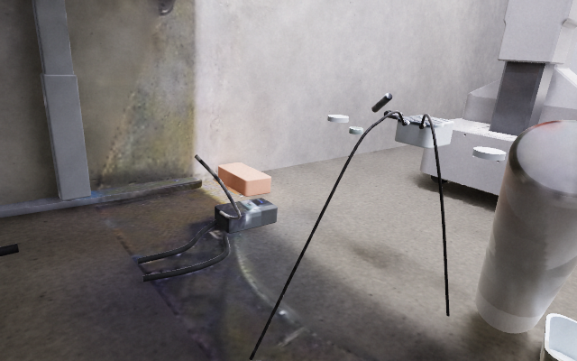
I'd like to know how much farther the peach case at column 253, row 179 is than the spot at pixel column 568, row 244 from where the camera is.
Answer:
0.87 meters.
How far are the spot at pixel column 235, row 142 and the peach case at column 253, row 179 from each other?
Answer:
0.24 meters.
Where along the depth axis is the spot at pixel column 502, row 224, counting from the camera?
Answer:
0.46 meters.
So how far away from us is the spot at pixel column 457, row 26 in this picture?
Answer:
2.16 meters.
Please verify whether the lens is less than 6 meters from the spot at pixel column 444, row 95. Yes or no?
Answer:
Yes.
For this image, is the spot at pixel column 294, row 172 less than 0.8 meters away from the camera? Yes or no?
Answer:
No.
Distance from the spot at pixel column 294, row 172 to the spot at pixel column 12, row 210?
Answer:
0.96 meters.
